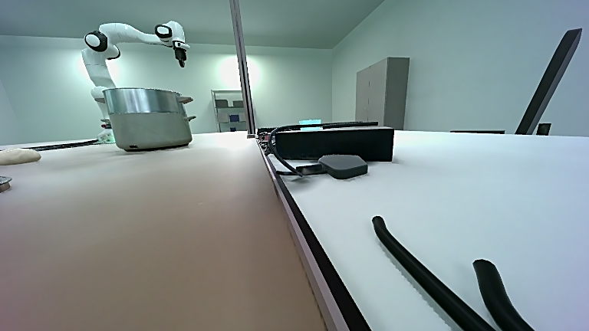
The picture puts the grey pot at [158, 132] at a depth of 62.3 centimetres.
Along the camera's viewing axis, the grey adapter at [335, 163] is 24.2 centimetres out.
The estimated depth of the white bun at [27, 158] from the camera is 51.4 centimetres.
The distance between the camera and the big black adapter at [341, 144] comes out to 30.3 centimetres.
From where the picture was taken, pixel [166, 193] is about 20.7 centimetres away.
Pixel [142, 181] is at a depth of 26.0 centimetres.
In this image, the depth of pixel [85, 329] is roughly 6.7 centimetres.
